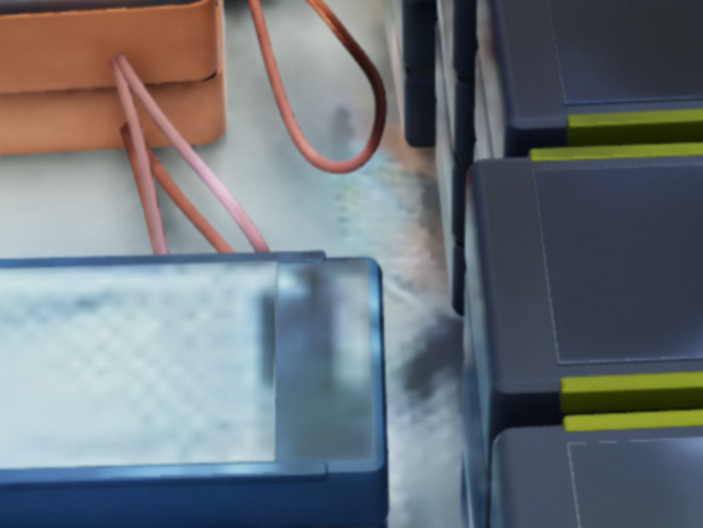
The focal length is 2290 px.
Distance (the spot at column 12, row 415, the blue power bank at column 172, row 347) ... 42 millimeters
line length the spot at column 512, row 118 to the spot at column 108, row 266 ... 118 millimeters
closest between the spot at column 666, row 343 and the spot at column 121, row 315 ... the spot at column 666, row 343
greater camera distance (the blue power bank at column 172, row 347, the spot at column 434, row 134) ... the spot at column 434, row 134
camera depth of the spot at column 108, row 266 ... 572 millimeters
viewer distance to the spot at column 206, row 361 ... 548 millimeters
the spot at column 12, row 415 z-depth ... 537 millimeters
